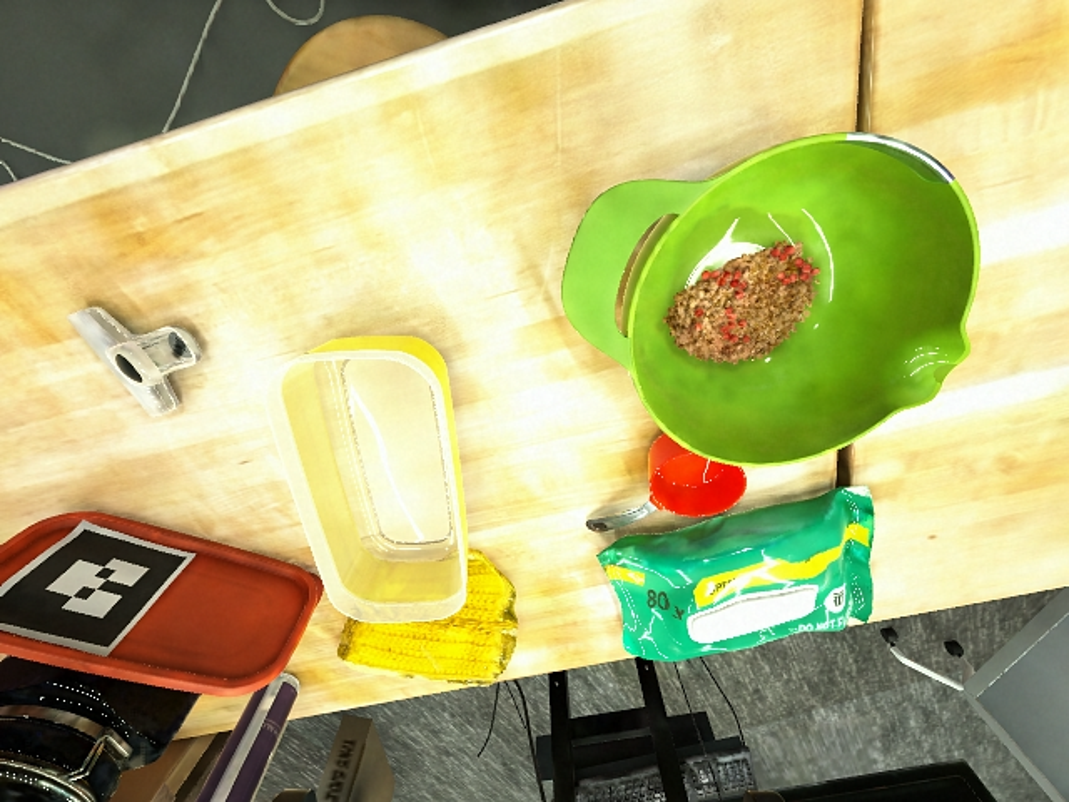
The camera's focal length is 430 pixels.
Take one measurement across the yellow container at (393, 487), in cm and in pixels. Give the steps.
Actual size ≈ 11.9 cm
Opposite edges: (291, 492), (460, 468)
Size in the image = √((460 − 291)² + (492 − 468)²) = 171 px
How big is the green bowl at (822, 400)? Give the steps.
Actual size ≈ 20.4 cm
Opposite edges: (599, 350), (980, 254)
Size in the image = √((980 − 599)² + (350 − 254)²) = 393 px
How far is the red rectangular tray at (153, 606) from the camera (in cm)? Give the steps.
Actual size ≈ 13.0 cm
Opposite edges: (137, 681), (170, 529)
Size in the image = √((170 − 137)² + (681 − 529)²) = 156 px
Depth = focal length × actual size / size in the image = 430 × 13.0 / 156 = 35.8 cm
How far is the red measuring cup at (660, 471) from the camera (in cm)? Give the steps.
Actual size ≈ 6.1 cm
Opposite edges: (656, 441), (667, 511)
Size in the image = √((667 − 656)² + (511 − 441)²) = 71 px
Depth = focal length × actual size / size in the image = 430 × 6.1 / 71 = 36.9 cm
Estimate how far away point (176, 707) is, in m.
0.358
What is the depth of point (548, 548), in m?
0.429
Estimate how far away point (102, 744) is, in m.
0.304
